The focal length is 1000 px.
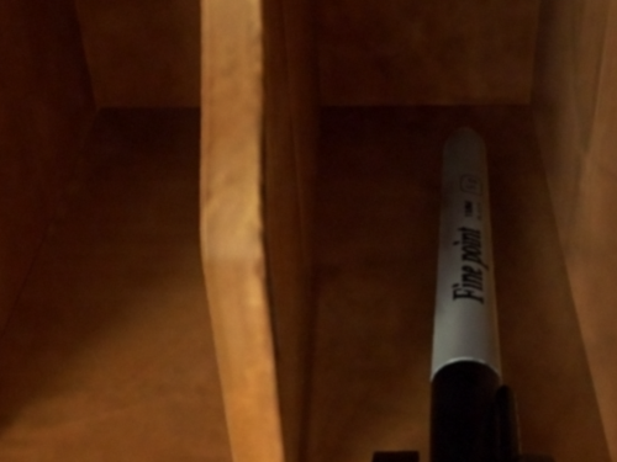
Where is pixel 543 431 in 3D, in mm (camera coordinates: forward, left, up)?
(182, -44, -37)

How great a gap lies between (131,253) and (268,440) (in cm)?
8.8

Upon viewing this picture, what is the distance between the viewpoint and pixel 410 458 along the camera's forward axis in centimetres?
14.7

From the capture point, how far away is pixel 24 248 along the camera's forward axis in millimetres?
227

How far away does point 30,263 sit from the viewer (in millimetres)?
231

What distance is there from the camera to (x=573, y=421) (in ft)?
0.603

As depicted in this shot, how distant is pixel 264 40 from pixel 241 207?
0.025m

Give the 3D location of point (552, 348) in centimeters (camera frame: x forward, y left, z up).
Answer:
(20.0, -5.0, -2.4)

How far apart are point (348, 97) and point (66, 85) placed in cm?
7.6

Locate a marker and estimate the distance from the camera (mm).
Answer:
(462, 304), 179 mm

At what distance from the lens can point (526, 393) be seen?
19.0 cm

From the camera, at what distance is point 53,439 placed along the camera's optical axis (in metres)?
0.189

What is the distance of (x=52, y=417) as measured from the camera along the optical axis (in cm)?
19.3

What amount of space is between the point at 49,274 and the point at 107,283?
0.56 inches

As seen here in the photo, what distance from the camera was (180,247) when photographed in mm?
234
